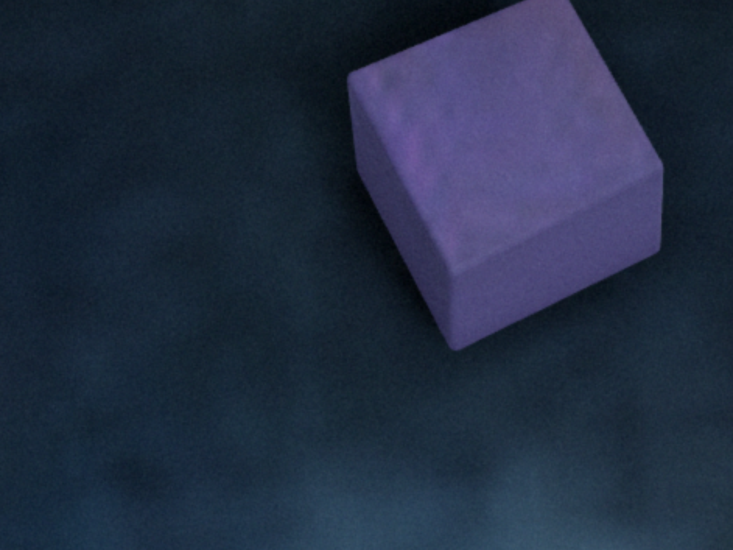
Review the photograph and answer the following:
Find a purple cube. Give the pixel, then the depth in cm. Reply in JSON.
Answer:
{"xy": [514, 158], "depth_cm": 46.5}

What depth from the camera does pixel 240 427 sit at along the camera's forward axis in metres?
0.487

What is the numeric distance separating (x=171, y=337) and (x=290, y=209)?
0.094ft

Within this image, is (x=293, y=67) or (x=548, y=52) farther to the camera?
(x=293, y=67)

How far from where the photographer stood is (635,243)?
486 millimetres

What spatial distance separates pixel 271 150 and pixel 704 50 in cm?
7.3

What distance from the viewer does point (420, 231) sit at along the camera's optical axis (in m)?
0.466

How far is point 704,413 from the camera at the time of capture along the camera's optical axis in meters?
0.485

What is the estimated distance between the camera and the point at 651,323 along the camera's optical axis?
0.490 meters

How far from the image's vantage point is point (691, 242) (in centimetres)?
49.5

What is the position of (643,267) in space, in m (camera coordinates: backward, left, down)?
(-0.494, -0.044, -0.001)

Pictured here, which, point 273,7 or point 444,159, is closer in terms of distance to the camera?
point 444,159

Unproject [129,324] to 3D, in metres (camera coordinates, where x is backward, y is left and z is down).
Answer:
(-0.494, 0.038, 0.008)

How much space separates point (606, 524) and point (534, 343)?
3.2cm

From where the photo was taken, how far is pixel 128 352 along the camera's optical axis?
1.614 feet

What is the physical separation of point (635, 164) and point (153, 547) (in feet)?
0.315

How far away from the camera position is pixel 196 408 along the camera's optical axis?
19.22 inches
